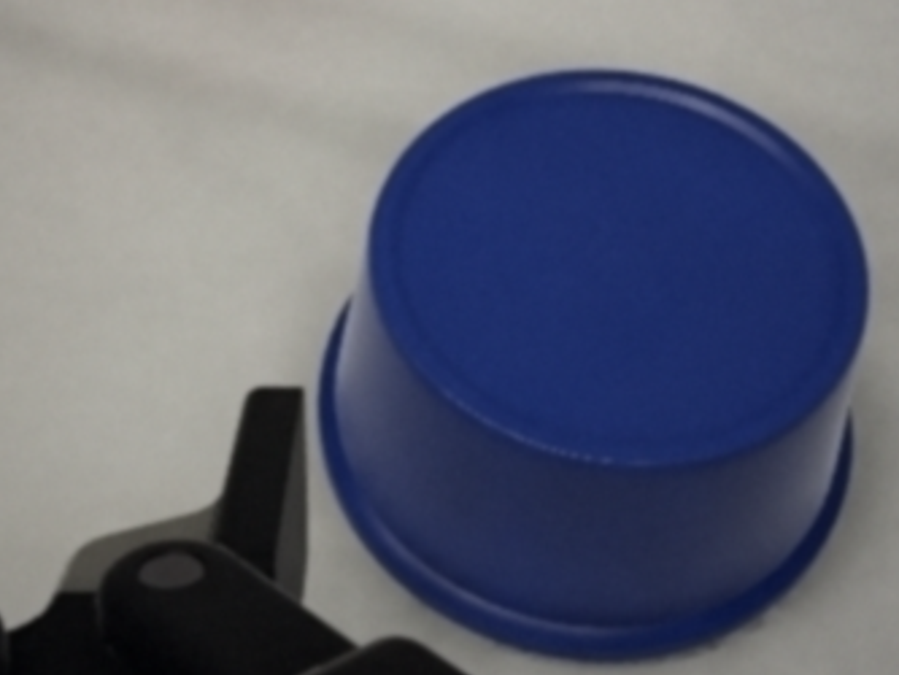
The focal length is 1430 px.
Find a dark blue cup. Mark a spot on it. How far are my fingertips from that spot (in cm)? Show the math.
Where the fingertips would meet: pixel (674, 407), depth: about 16.9 cm
Dark blue cup: pixel (651, 433), depth: about 16.1 cm
Ahead = object depth - fingertip depth = 16.1 - 16.9 = -0.8 cm
Right of the fingertips: about -0.4 cm
Down from the fingertips: about 0.2 cm
Distance = sqrt(ahead^2 + right^2 + down^2) = sqrt((-0.8)^2 + (-0.4)^2 + 0.2^2) = 0.9 cm
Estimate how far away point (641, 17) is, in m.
0.257
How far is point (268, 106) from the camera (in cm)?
24.6
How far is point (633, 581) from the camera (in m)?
0.175
